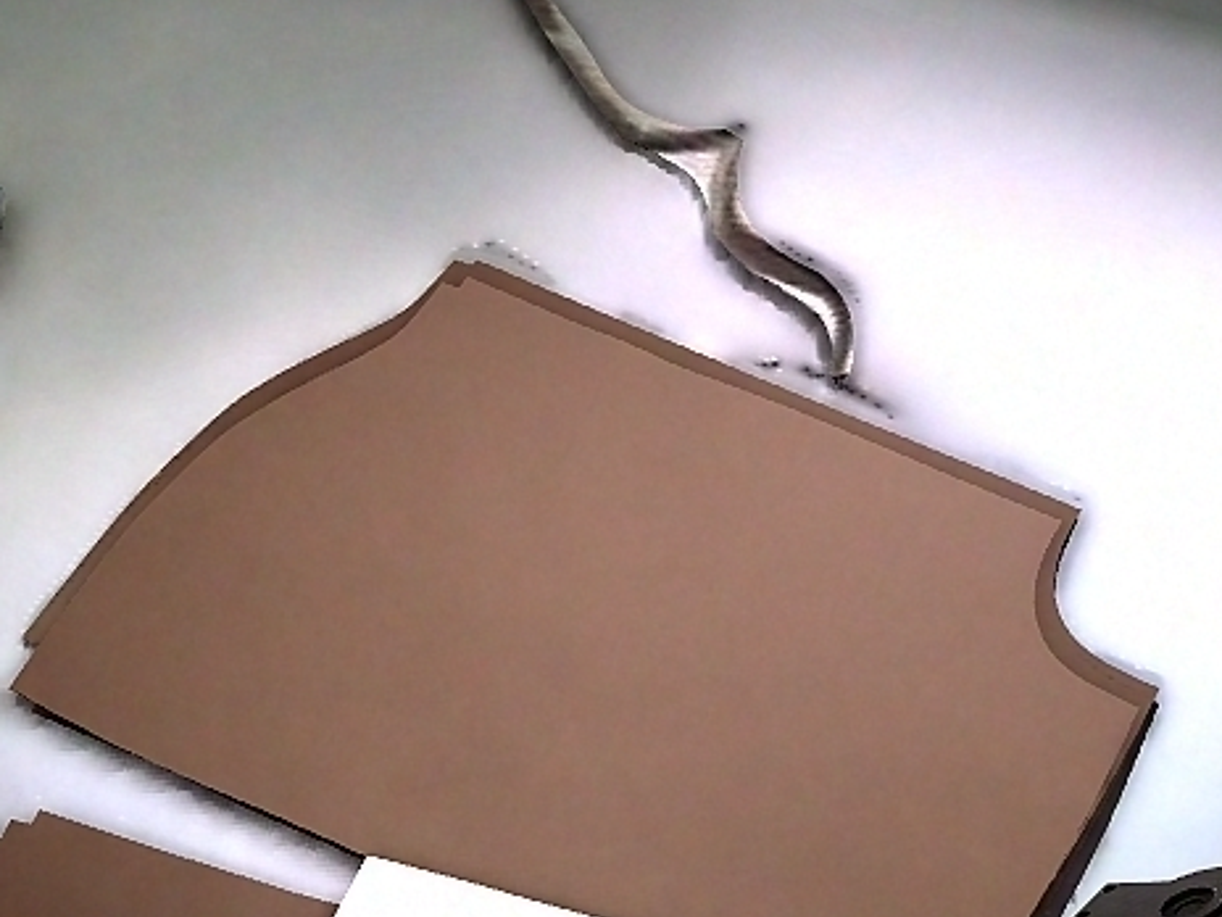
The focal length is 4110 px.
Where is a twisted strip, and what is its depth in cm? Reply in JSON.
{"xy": [720, 151], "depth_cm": 249.6}
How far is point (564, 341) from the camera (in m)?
2.398
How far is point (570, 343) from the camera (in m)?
2.397
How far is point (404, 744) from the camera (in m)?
2.226
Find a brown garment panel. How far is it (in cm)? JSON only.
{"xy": [314, 604], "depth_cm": 227.4}
